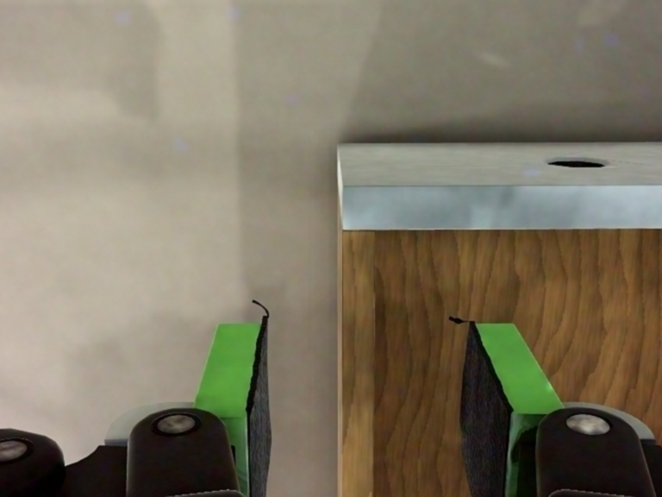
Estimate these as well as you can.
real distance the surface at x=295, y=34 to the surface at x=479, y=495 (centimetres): 11
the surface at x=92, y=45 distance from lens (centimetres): 19
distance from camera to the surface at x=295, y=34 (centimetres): 19
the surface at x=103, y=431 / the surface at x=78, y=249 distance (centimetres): 5
